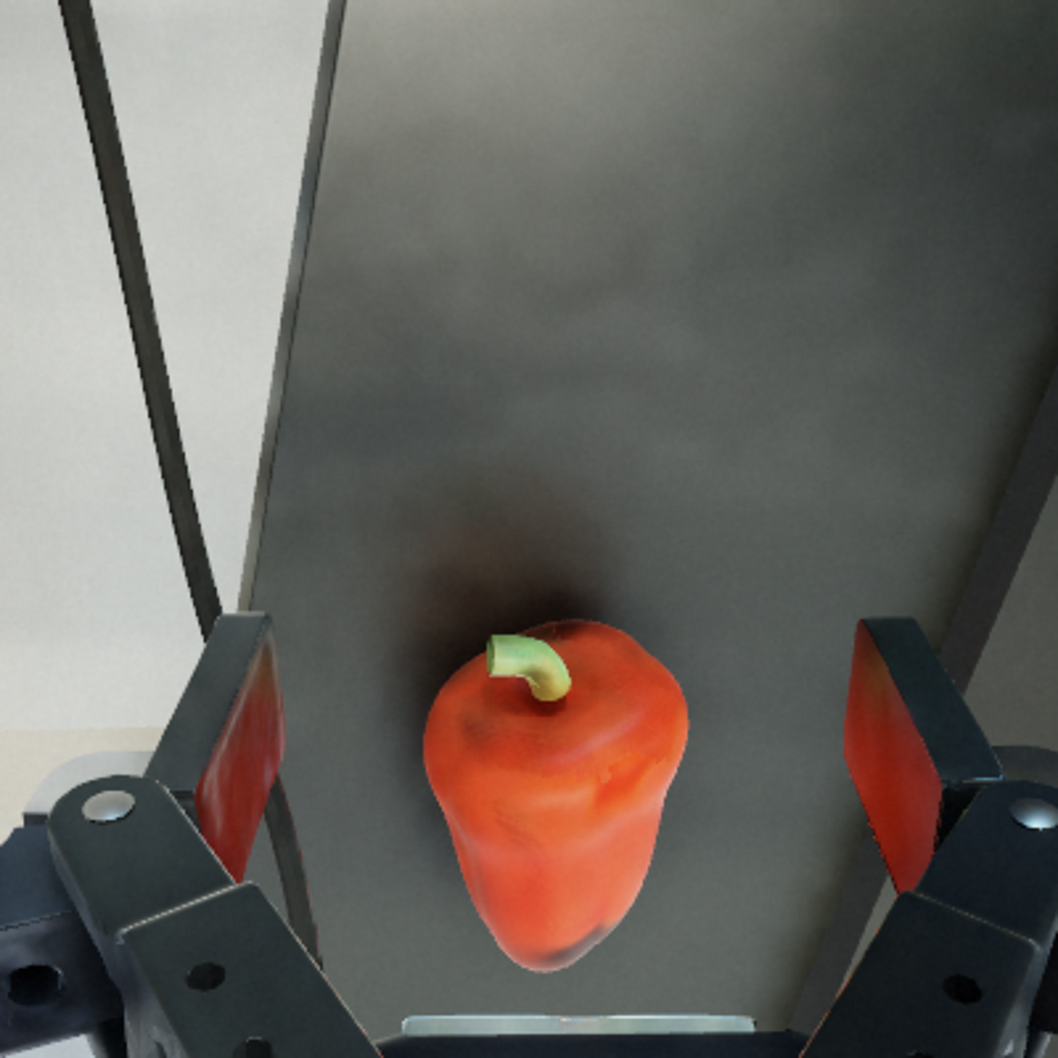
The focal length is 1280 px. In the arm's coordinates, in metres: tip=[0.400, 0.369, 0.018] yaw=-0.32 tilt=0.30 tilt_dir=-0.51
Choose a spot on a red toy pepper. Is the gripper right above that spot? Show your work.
Red toy pepper: pixel (577, 839)
Spot straight below the gripper: (444, 436)
Offset right in the picture ≈ 0.011 m
Offset up in the picture ≈ -0.062 m
Picture right, in the arm's axes = (cos(yaw), sin(yaw)) = (cos(-0.32), sin(-0.32)) = (0.949, -0.315)
Picture up, in the arm's axes = (-sin(yaw), cos(yaw)) = (0.315, 0.949)
Move = offset right · picture right + offset up · picture up = 0.011 · (0.949, -0.315) + (-0.062) · (0.315, 0.949) = (-0.009, -0.062) m
New position = tip + move = (0.400, 0.369) + (-0.009, -0.062) = (0.391, 0.307) m
Length of the move = √((-0.009)² + (-0.062)²) = 0.063 m
Lined up (within 0.02 m)? 0.063 ≥ 0.02, so no
